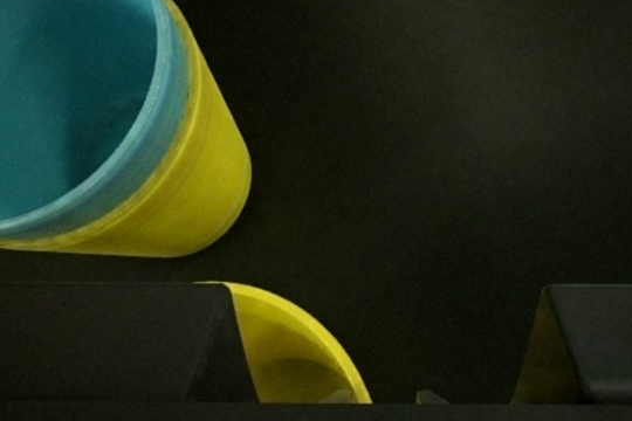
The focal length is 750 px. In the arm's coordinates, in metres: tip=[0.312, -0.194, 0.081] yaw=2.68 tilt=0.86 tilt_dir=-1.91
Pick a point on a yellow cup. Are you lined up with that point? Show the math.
Yellow cup: at (183, 205)
Spot straight below the gripper: (417, 400)
Gap right in the picture ≈ -0.058 m
Gap up in the picture ≈ 0.051 m
Picture right, in the arm's axes = (cos(yaw), sin(yaw)) = (cos(2.68), sin(2.68)) = (-0.895, 0.445)
Picture up, in the arm's axes = (-sin(yaw), cos(yaw)) = (-0.445, -0.895)
Move = gap right * picture right + gap up * picture up = -0.058 * (-0.895, 0.445) + 0.051 * (-0.445, -0.895) = (0.029, -0.071) m
New position = tip + move = (0.312, -0.194) + (0.029, -0.071) = (0.341, -0.265) m
Length of the move = sqrt(0.029^2 + (-0.071)^2) = 0.077 m
Lined up (within 0.02 m)? 0.077 >= 0.02, so no
